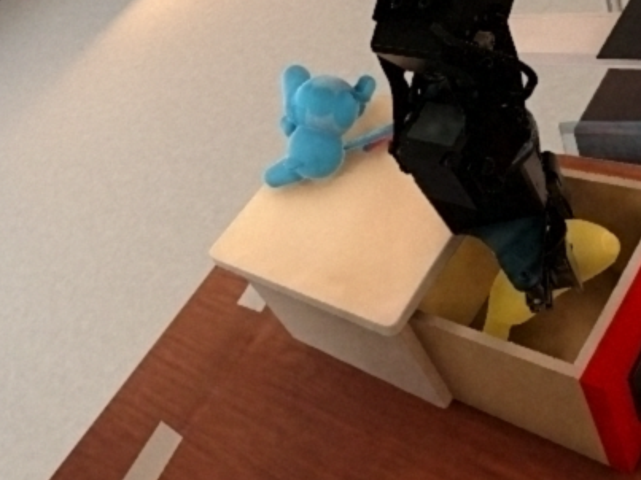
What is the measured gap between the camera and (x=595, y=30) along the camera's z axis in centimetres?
57.4

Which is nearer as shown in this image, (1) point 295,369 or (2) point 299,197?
(2) point 299,197

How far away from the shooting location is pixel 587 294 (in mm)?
418

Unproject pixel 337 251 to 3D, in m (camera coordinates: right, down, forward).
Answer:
(0.010, 0.007, 0.392)

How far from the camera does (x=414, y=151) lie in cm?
26.8

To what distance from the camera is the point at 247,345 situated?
52.0 cm

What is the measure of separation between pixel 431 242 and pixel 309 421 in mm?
158

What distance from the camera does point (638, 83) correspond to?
878mm

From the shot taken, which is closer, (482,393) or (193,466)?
(482,393)

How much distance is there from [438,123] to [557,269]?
10.5 centimetres

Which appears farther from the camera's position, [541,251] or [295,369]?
[295,369]

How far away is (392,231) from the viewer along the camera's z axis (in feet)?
1.261

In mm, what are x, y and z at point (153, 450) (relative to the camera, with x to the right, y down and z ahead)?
(-115, 145, 493)

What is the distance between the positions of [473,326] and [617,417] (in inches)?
5.18

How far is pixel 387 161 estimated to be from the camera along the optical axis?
42.4 cm

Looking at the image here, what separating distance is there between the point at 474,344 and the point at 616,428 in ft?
0.235

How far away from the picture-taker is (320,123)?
415 mm
